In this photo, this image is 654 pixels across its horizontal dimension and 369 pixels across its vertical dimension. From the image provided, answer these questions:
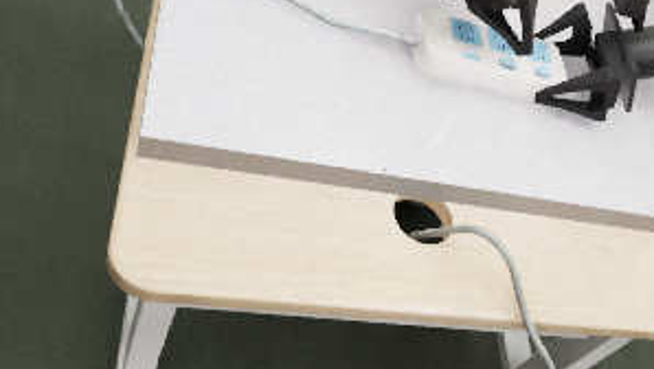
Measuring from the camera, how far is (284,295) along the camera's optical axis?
1.806ft

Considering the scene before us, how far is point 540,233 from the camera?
66.7 centimetres

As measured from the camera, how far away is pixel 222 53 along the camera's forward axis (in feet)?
2.075

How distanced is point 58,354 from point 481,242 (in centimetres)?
74.4

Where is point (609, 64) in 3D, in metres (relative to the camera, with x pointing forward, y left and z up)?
(0.681, -0.285, 0.121)

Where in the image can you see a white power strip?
(444,60)

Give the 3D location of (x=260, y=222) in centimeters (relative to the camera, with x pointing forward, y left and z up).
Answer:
(58.0, 5.1, -3.0)

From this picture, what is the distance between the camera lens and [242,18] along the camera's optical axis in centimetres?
66.5

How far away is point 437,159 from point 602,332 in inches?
8.77

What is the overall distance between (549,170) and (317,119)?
0.239 m

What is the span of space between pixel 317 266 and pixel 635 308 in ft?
1.037

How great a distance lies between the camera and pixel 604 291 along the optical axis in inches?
25.62

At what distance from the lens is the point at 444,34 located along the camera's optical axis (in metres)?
0.697

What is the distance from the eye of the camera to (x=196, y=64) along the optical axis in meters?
0.616

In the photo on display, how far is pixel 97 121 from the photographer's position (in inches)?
53.81
